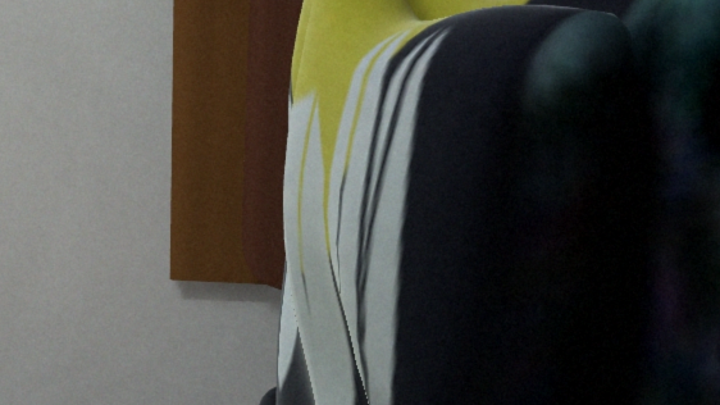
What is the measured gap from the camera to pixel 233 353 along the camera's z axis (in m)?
1.138

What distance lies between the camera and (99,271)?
3.613ft

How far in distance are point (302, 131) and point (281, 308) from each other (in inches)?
3.06

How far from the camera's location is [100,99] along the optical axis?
105.0cm

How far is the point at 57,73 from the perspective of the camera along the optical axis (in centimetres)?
104.0

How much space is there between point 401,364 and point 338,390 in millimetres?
53

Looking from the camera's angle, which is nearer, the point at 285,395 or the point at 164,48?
the point at 285,395

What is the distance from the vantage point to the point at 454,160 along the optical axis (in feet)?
0.172

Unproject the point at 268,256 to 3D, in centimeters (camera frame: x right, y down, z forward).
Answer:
(-11.0, 6.6, 106.0)

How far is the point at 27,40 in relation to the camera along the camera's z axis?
3.375 ft

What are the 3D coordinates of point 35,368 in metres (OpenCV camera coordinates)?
(-0.416, 0.213, 1.128)

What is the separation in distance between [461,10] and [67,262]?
3.551 ft

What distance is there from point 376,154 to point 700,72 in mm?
24

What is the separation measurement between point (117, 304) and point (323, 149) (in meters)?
1.074

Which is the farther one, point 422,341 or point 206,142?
point 206,142

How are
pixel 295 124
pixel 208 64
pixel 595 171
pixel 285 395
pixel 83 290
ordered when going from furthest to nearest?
pixel 83 290
pixel 208 64
pixel 285 395
pixel 295 124
pixel 595 171

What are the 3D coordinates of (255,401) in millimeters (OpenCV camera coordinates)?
(-137, 262, 1157)

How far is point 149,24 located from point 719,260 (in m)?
1.036

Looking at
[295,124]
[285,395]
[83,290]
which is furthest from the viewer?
[83,290]

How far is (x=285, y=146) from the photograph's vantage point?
40.49 inches

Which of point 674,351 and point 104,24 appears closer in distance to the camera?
point 674,351

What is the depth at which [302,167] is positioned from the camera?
0.103 metres

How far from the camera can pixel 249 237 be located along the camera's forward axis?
1053 mm
